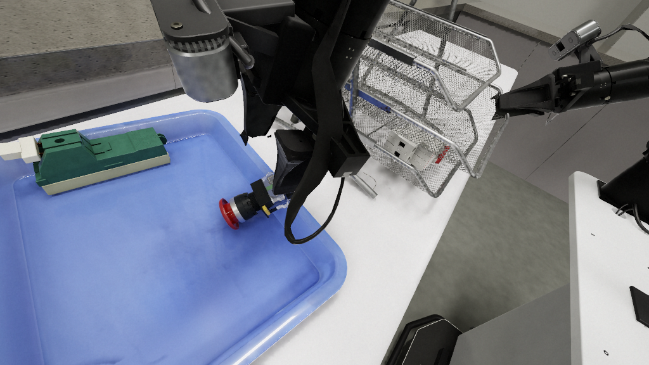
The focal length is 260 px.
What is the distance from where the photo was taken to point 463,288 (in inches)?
46.50

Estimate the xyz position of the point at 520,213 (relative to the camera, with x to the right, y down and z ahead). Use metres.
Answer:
(1.241, 0.199, 1.648)

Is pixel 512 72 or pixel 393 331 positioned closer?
pixel 393 331

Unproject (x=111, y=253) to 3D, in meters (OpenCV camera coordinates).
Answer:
(-0.200, 0.066, 0.244)

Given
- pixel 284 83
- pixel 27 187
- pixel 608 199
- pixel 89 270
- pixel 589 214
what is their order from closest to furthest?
pixel 284 83
pixel 89 270
pixel 27 187
pixel 589 214
pixel 608 199

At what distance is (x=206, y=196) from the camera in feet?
1.019

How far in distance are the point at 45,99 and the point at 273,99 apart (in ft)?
1.171

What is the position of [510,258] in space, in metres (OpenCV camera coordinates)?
(0.982, 0.400, 1.370)

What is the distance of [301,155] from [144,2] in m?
0.509

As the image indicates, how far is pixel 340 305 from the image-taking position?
0.260 meters

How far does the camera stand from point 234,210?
0.266 metres

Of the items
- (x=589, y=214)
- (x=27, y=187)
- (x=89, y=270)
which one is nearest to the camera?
(x=89, y=270)

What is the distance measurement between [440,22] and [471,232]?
4.250 ft

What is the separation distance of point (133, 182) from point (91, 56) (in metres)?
0.171

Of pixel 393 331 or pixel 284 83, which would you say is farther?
pixel 393 331

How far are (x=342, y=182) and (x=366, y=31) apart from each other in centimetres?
9.4

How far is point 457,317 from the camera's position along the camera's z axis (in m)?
1.078

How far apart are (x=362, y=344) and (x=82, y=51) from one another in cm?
45.4

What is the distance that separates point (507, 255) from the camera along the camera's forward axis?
4.531ft

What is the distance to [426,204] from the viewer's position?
1.283 feet

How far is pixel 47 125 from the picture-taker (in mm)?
362

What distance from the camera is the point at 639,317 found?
0.327 meters
